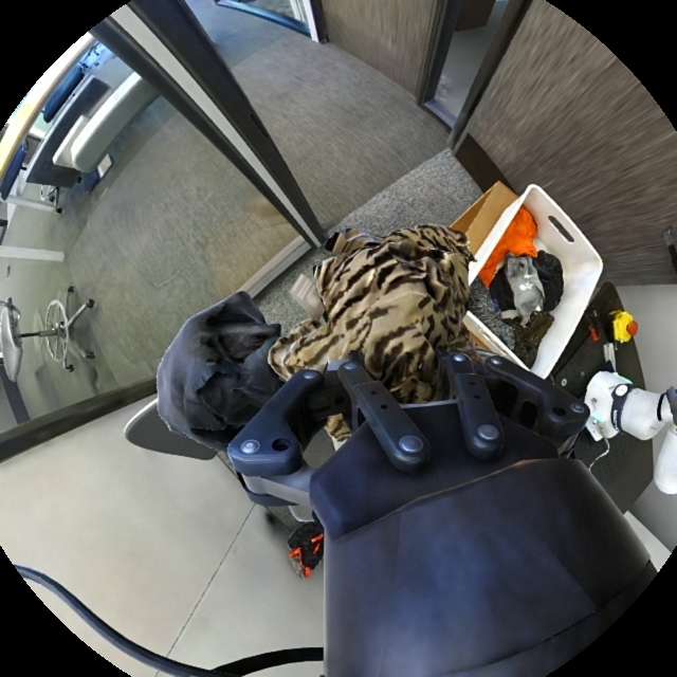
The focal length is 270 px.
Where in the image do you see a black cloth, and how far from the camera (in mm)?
(551,270), 575 mm

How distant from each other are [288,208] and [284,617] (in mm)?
1984

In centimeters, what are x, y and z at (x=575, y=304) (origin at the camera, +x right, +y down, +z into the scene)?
(59.8, -8.7, 50.1)

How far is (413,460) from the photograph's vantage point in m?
0.07

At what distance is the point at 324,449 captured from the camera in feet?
2.14

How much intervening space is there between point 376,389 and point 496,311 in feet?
2.11

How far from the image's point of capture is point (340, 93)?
1.22 m

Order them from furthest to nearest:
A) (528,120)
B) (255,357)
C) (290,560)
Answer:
(290,560)
(528,120)
(255,357)

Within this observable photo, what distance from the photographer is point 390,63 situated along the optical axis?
1.03 m

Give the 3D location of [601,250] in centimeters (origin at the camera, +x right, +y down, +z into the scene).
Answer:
(101.8, -34.2, 66.8)

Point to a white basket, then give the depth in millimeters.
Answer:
(573, 261), 545 millimeters

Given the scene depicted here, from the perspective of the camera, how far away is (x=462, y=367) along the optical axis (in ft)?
0.38

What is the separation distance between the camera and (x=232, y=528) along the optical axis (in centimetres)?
122.6

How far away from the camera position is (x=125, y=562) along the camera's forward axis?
0.60 meters

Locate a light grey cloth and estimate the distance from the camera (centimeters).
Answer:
(515,271), 58.7 centimeters

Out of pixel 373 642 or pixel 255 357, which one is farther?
pixel 255 357

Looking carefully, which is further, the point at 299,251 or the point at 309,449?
the point at 299,251

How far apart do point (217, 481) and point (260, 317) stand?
1597 mm

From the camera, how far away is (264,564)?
1.19m

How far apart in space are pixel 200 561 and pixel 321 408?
58.19 inches

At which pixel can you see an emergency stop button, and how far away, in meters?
(619,330), 0.466 meters
